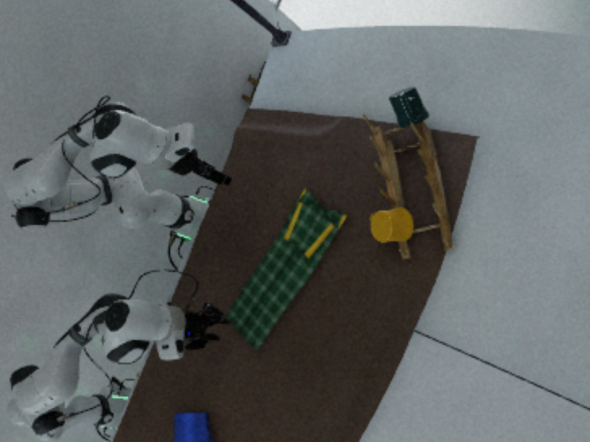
quick q: the wooden peg rack at (x=438, y=191) under 70 inches from the cam?
(A) No (B) Yes
(B) Yes
Which of pixel (x=20, y=104) and pixel (x=247, y=38) is at the greater distance from the camera?
(A) pixel (x=20, y=104) (B) pixel (x=247, y=38)
(B) pixel (x=247, y=38)
Camera distance of pixel (x=328, y=339)?
(A) 20 inches (B) 41 inches
(B) 41 inches
70 inches — is pixel (x=346, y=300) closer than that to the camera?
(A) Yes (B) No
(A) Yes
Find how much deeper pixel (x=47, y=334) is than pixel (x=550, y=399) in this image.
(A) 71 inches (B) 149 inches (C) 34 inches
(C) 34 inches
